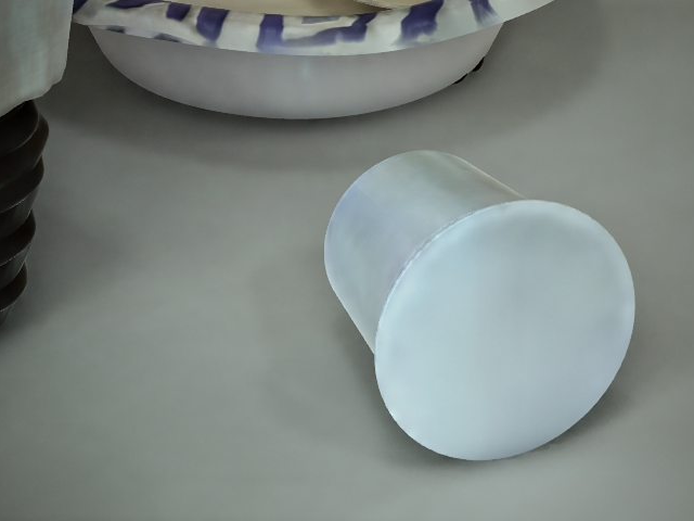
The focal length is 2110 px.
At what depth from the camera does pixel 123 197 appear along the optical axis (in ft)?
1.500

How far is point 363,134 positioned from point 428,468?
0.122 meters

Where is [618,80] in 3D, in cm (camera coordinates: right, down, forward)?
(6.5, -4.3, 50.4)

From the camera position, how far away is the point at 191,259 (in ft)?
1.432

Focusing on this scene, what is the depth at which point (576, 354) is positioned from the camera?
37.9 centimetres

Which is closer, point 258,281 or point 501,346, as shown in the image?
point 501,346

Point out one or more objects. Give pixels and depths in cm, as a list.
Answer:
- small white cup (433,242): 35.9 cm

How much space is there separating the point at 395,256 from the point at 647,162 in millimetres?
118

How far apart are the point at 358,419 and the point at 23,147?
80 mm

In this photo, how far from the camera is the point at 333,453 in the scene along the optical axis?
0.383m

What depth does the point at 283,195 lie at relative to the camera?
0.458m

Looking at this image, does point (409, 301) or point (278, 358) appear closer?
point (409, 301)

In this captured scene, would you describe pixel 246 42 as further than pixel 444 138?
No

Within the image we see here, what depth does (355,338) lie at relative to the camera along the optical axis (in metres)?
0.414

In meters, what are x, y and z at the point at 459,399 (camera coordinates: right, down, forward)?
(0.020, 0.025, 0.373)

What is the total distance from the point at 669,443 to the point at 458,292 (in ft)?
0.176

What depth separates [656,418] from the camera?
1.289 ft

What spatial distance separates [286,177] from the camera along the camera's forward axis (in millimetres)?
465
